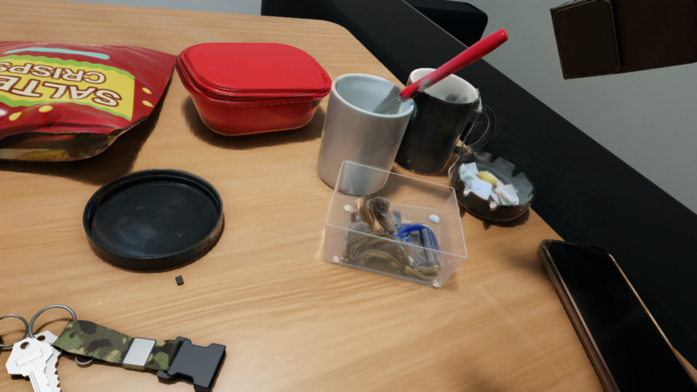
Estimate depth: the point at x=481, y=335. roughly 30.3 centimeters
Where along the depth axis is the black round lid at x=117, y=215, counting from the camera? roughly 30.6 centimeters
What's the camera depth reading for the black phone at x=630, y=336? roughly 32.3 centimeters
Judging from the image, how far is the red container at x=240, y=120 from the black round lid at x=117, y=215? roughly 14.7 centimeters
Could you estimate how far the red container at x=240, y=120 is from the camera? roughly 39.3 centimeters
Less than 30 centimeters from the camera: is that where the point at x=319, y=207 is? Return a boolean. false
